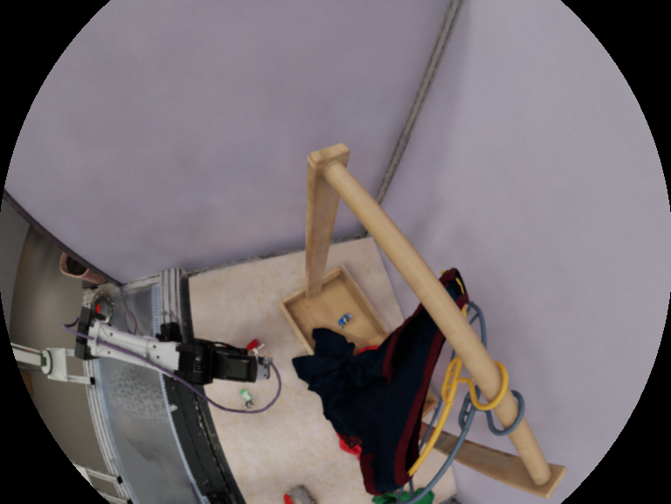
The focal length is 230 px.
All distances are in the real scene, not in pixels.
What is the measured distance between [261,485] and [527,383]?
0.789 m

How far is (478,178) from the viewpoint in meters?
0.363

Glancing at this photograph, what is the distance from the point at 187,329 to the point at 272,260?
39.7 cm

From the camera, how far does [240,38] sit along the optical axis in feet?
0.760

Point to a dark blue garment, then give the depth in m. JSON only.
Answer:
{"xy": [390, 394], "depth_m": 0.370}

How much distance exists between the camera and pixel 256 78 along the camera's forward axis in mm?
309

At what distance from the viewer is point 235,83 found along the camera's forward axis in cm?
30.3

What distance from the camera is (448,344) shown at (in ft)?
1.778

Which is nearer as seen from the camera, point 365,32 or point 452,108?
point 365,32

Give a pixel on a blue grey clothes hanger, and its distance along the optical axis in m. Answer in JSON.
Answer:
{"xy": [464, 428], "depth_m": 0.202}

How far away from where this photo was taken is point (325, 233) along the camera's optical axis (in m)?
0.400

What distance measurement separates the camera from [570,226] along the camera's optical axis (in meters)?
0.204

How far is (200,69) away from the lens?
252 mm

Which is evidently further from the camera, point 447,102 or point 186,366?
point 447,102

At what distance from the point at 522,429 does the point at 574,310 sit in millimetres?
199

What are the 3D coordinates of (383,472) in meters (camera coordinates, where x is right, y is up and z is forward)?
(0.070, -0.319, 0.223)

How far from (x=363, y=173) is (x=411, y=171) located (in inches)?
5.50

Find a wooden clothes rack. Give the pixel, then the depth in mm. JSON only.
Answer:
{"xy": [320, 297], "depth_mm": 757}

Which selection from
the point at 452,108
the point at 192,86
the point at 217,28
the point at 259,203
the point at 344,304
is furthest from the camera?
the point at 344,304

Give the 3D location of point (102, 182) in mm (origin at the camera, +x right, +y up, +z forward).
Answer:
(-532, 159, 323)

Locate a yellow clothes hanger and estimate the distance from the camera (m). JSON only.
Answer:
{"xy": [457, 360], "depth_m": 0.246}
